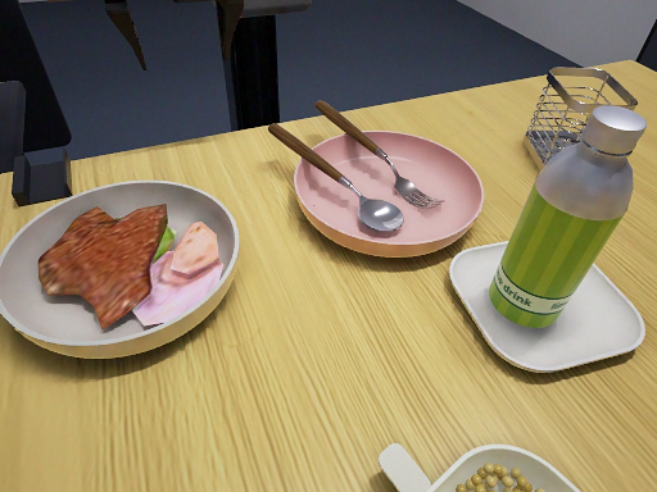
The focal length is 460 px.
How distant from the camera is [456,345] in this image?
0.38m

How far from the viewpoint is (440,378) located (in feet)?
1.17

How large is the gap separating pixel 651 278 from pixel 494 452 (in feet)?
0.88

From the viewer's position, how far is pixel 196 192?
456mm

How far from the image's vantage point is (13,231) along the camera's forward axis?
0.46m

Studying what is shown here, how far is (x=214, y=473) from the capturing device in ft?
0.99

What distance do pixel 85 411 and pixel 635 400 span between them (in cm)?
40.7

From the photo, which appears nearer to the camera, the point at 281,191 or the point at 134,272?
the point at 134,272

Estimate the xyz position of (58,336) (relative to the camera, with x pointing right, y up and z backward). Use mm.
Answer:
(-215, -72, -367)

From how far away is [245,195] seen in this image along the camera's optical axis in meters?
0.51

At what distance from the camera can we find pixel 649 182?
55.8 centimetres

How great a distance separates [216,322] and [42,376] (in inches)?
5.17

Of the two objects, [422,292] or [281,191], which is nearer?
[422,292]

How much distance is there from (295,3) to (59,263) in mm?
620

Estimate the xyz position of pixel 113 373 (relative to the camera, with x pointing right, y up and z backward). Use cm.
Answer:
(-16.3, -9.7, -35.0)

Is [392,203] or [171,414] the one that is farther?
[392,203]

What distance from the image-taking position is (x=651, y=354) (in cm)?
38.1
